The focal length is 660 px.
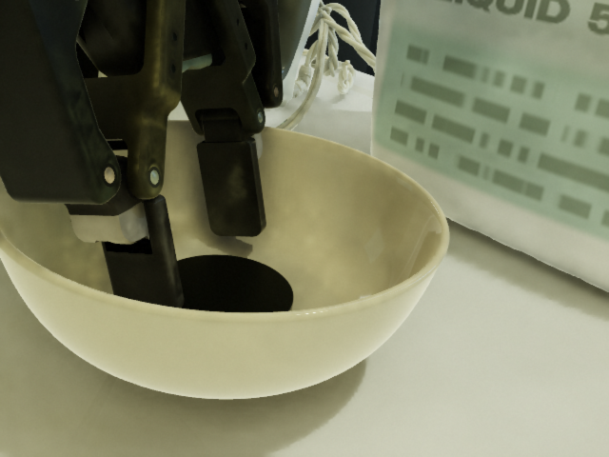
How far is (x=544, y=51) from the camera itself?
10.88 inches

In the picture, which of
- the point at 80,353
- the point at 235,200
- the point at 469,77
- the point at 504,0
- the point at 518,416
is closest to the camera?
the point at 80,353

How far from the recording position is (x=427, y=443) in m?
0.194

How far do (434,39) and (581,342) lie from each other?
15.4 cm

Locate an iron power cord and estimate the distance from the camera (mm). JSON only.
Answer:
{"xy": [323, 30], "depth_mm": 471}

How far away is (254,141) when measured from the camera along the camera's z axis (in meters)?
0.247

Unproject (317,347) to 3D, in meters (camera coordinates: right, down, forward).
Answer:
(0.003, 0.029, 0.163)

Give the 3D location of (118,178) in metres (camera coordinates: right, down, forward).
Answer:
(-0.047, -0.013, 0.167)

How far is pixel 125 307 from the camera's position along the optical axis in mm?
149

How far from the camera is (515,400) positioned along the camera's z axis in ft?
0.712

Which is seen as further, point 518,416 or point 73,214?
point 518,416

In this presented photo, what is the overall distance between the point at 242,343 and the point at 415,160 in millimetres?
209

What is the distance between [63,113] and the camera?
14.8cm

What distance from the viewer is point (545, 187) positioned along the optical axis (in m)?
0.290

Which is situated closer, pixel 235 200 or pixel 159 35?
pixel 159 35

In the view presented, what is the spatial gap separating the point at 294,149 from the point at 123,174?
10.2 cm

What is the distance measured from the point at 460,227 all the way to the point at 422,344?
11.1 centimetres

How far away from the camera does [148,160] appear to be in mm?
179
